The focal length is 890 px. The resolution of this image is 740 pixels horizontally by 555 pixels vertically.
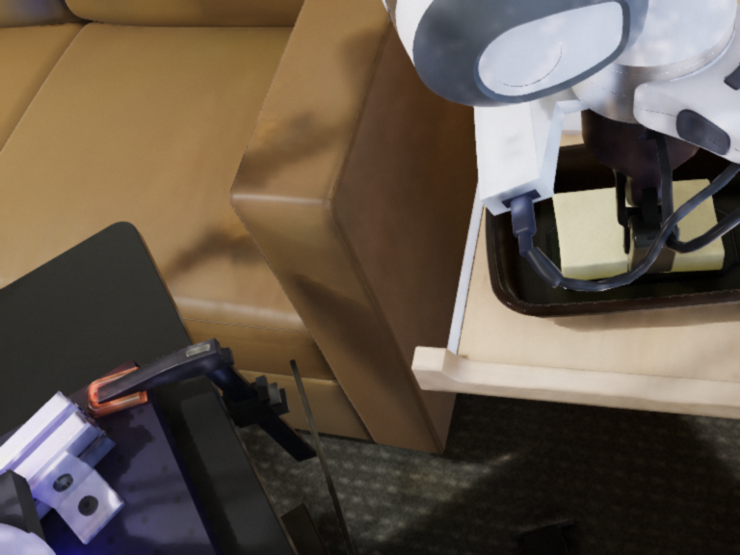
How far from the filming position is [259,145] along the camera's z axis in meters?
0.83

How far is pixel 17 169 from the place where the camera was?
126.7cm

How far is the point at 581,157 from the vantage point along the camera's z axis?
689 millimetres

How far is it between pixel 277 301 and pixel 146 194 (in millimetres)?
258

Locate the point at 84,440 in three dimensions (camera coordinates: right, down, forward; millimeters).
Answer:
(-191, 109, 595)

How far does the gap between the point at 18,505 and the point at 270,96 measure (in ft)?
1.51

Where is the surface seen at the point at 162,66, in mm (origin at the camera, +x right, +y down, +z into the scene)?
(-307, -311, 1314)

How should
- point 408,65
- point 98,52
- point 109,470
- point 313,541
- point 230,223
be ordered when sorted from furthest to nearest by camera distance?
point 98,52
point 313,541
point 230,223
point 408,65
point 109,470

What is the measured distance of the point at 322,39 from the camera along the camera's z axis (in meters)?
0.89

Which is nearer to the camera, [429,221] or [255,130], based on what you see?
[255,130]

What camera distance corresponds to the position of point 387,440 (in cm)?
125.6

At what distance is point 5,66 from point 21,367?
88.7 centimetres

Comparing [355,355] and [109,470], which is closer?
[109,470]

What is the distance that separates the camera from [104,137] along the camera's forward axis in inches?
49.13

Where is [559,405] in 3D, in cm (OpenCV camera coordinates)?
(29.0, 19.6, 136.5)

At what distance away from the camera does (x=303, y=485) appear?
1396 millimetres

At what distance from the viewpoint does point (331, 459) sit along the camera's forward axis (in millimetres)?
1407

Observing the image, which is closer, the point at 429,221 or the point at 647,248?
the point at 647,248

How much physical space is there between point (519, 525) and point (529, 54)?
1.00 meters

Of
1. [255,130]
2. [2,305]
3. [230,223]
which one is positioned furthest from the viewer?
[230,223]

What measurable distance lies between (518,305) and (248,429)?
0.93m

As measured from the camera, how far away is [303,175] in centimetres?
79.5

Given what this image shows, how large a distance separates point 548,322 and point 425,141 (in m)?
0.42
